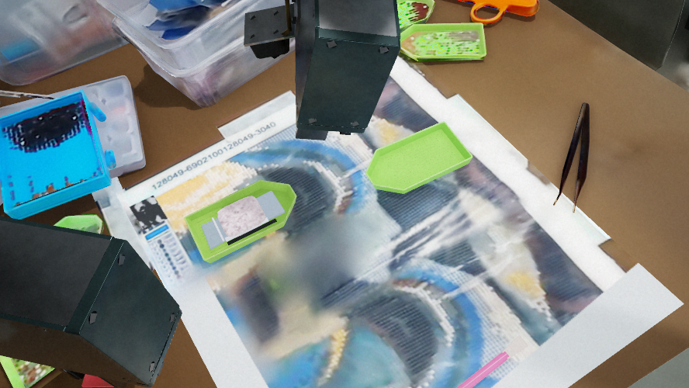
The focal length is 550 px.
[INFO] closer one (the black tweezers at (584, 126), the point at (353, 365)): the point at (353, 365)
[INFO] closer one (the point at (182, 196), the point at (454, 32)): the point at (182, 196)
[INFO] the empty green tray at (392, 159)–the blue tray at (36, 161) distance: 312 mm
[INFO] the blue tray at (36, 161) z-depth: 488 mm
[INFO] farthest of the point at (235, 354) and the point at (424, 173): the point at (424, 173)
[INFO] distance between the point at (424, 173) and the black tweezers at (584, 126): 154 mm
